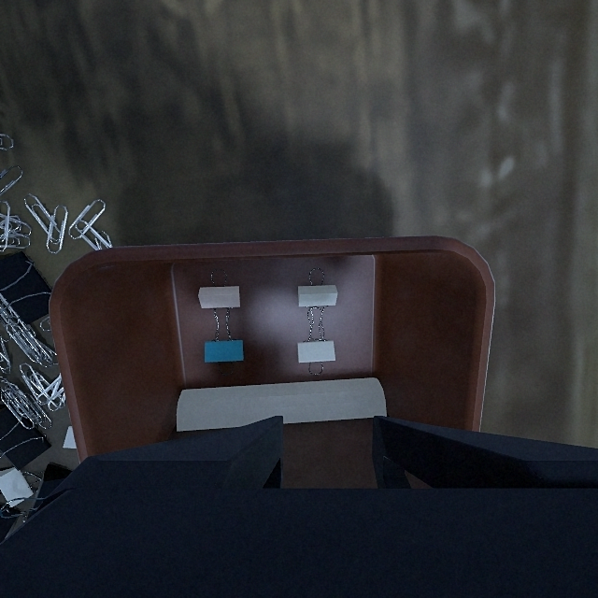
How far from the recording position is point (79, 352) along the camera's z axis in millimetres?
118

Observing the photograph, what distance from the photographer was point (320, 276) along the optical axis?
0.202m

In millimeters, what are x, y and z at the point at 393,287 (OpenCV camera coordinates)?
(47, -6, 188)

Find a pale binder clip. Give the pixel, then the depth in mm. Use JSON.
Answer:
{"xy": [221, 299], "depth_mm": 194}

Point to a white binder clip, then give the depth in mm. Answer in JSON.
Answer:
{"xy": [326, 295], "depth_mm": 197}

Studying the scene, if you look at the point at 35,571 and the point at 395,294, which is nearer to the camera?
the point at 35,571

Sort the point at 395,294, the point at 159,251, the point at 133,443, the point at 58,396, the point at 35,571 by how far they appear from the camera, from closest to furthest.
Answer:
1. the point at 35,571
2. the point at 159,251
3. the point at 133,443
4. the point at 395,294
5. the point at 58,396

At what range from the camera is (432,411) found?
0.158m

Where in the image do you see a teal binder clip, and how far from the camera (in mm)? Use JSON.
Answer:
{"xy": [213, 352], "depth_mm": 202}

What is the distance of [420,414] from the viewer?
0.551 feet

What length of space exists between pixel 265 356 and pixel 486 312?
0.123 meters

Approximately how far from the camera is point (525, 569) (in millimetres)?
32

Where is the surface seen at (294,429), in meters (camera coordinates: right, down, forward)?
(-0.002, 0.067, 0.196)

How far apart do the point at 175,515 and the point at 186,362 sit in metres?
0.179

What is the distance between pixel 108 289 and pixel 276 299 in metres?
0.088

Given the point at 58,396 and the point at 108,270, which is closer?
the point at 108,270

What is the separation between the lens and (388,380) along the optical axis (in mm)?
204

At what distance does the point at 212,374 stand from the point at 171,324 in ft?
0.119

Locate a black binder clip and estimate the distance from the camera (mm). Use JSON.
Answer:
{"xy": [19, 279], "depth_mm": 184}

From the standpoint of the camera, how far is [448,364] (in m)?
0.143

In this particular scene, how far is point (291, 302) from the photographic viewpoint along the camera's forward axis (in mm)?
204
